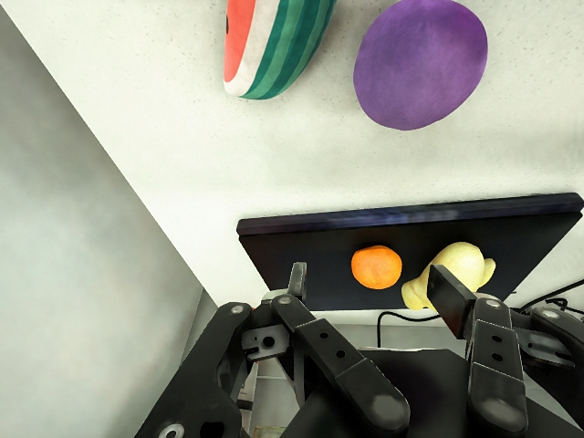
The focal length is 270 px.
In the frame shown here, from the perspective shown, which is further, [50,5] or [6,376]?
[6,376]

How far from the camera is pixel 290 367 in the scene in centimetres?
10.5

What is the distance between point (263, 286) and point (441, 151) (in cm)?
33.4

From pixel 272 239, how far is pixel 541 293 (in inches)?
17.35

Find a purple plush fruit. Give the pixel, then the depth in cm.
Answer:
(406, 53), 11.9 cm

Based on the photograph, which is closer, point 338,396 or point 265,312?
point 338,396

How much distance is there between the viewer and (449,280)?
0.13 meters

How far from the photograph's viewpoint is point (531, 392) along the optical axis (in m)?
0.47

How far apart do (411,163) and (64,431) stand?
0.45 m

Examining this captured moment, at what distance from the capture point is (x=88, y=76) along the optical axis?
20.5cm

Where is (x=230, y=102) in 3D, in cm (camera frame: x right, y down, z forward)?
(-4.6, -9.0, 20.9)

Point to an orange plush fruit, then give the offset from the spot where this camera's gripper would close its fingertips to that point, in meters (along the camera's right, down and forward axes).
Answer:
[380, 260], offset (0.049, 0.010, 0.110)

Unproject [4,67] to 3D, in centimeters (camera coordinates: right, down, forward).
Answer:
(-24.3, -12.9, 24.4)

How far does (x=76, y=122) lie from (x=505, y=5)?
1.298ft

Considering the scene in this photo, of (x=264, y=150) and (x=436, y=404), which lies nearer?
(x=436, y=404)

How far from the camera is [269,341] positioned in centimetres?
9.3

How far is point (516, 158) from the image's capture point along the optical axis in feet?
0.72

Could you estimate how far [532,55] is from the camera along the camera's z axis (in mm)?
163

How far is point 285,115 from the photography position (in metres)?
0.21
